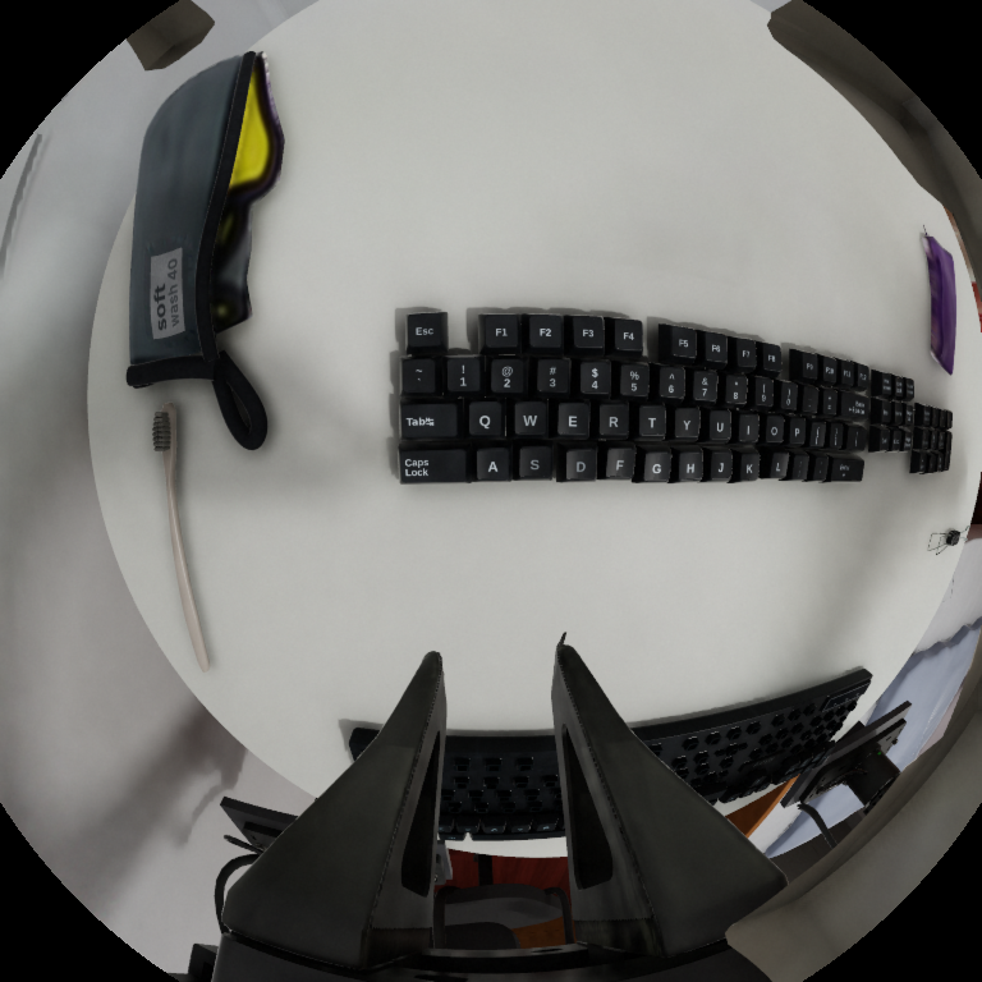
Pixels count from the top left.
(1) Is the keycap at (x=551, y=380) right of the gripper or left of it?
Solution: right
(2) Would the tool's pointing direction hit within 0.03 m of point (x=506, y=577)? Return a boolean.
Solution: false
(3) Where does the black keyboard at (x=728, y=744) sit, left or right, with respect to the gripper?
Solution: right
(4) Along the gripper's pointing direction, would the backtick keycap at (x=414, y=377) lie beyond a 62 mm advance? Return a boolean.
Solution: true
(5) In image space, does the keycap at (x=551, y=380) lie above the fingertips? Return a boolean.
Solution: true
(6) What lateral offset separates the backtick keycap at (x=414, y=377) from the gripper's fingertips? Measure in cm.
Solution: left: 3.3
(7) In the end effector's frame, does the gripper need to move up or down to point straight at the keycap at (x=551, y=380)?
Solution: up
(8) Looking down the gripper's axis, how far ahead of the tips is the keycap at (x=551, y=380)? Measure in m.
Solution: 0.097
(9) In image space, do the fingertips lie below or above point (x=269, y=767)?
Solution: above
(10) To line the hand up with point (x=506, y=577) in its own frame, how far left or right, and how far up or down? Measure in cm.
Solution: right: 0.5; down: 4.3
